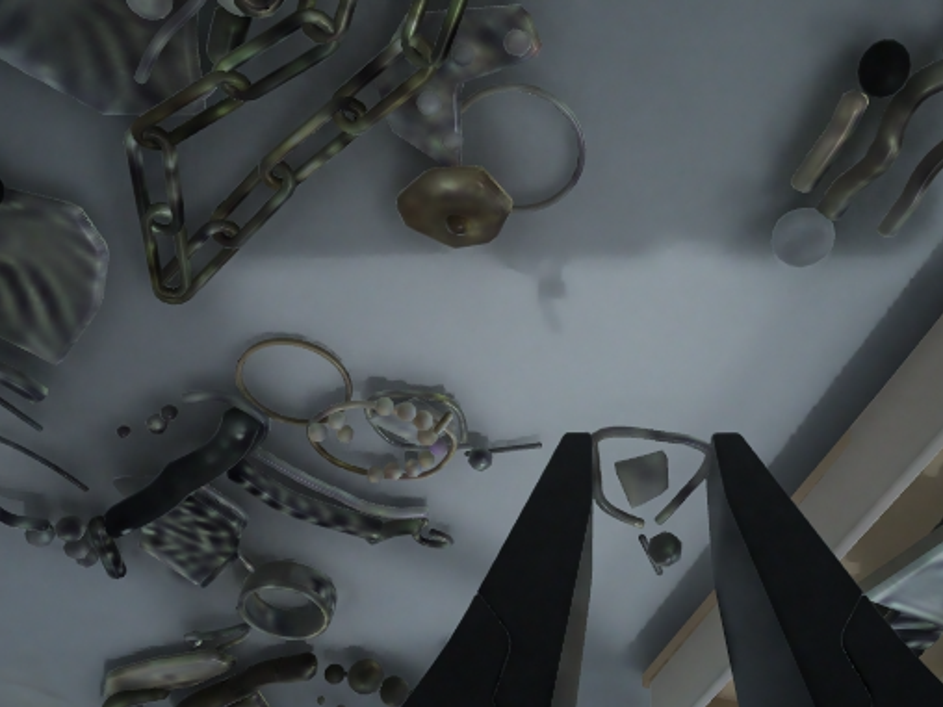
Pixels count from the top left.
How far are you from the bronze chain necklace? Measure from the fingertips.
roughly 7.0 cm

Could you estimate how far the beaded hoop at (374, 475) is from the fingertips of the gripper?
roughly 7.8 cm

